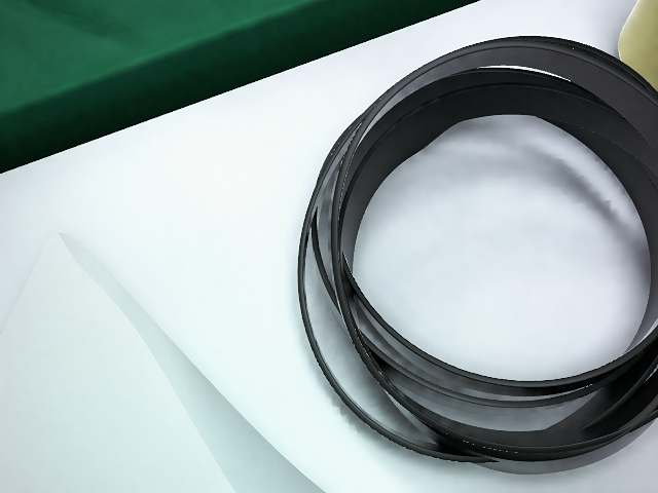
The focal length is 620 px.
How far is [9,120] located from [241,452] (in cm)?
24.7

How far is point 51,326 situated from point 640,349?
30.9 cm

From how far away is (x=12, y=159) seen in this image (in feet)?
1.35

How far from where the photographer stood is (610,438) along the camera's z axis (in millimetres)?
279

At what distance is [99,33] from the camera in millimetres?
400

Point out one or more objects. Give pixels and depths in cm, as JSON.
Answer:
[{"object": "black band", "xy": [437, 369], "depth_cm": 31.4}]

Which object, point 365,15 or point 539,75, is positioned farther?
point 365,15

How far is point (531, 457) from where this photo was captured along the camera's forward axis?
0.935 feet

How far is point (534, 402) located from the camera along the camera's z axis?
0.30 m

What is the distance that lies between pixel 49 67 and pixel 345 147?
0.20 meters

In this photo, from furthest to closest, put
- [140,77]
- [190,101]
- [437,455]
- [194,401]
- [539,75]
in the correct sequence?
[190,101]
[140,77]
[539,75]
[194,401]
[437,455]

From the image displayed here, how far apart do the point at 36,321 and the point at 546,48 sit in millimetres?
304

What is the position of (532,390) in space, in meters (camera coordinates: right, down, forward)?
(0.100, 0.071, 0.304)

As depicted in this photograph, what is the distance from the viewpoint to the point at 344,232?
34.6 centimetres

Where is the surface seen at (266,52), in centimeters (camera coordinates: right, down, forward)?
(-4.3, -13.6, 43.2)

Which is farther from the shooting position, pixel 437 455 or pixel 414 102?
pixel 414 102

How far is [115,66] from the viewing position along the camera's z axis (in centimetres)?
38.9

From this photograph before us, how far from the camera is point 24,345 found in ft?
1.12
